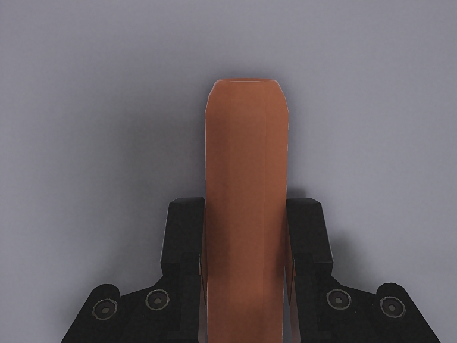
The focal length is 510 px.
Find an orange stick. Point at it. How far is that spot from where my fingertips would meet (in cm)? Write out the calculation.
Where the fingertips would meet: at (245, 214), depth: about 12.5 cm
Orange stick: at (239, 172), depth: about 11.1 cm
Forward = object depth - fingertip depth = 11.1 - 12.5 = -1.4 cm
Right of the fingertips: about -0.2 cm
Down from the fingertips: about -1.0 cm
Distance = sqrt(forward^2 + right^2 + down^2) = sqrt((-1.4)^2 + (-0.2)^2 + (-1.0)^2) = 1.7 cm
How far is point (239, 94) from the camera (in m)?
0.108
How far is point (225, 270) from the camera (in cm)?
11.7
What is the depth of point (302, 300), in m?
0.098
